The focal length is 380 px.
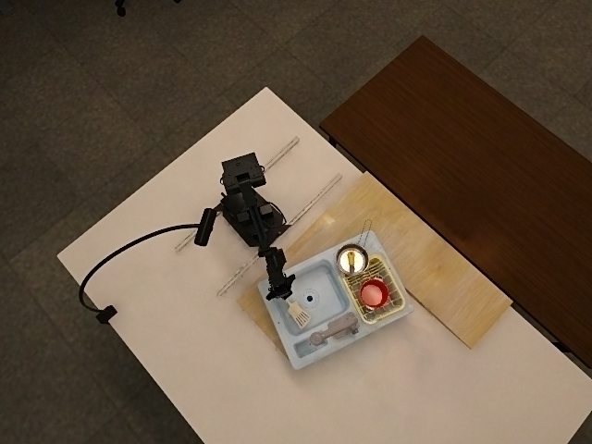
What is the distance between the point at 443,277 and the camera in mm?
1230

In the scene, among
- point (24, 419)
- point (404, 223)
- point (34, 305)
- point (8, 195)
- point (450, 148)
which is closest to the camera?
point (404, 223)

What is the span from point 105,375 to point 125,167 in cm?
110.3

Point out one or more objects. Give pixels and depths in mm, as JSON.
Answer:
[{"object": "yellow drying rack", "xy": [373, 262], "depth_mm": 1199}, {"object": "spatula", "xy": [298, 311], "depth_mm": 1166}, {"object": "red container", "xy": [371, 290], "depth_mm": 1185}]

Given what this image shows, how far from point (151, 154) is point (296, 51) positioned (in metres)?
1.104

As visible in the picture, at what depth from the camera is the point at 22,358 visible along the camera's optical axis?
1.872m

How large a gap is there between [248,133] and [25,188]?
154.0 centimetres

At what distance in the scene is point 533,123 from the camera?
1429 millimetres

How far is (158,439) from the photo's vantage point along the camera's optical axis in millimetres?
1762

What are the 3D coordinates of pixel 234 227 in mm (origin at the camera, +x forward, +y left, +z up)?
(1271, 206, -17)

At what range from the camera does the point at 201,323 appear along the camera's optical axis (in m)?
1.204

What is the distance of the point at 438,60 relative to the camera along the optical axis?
1.516m

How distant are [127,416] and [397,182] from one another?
1.626 meters

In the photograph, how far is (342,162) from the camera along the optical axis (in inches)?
53.81

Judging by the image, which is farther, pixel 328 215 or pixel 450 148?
pixel 450 148

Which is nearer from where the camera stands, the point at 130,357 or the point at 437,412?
the point at 437,412

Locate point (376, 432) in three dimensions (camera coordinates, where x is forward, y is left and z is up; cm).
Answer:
(111.0, -23.3, -61.4)

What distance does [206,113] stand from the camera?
7.468ft
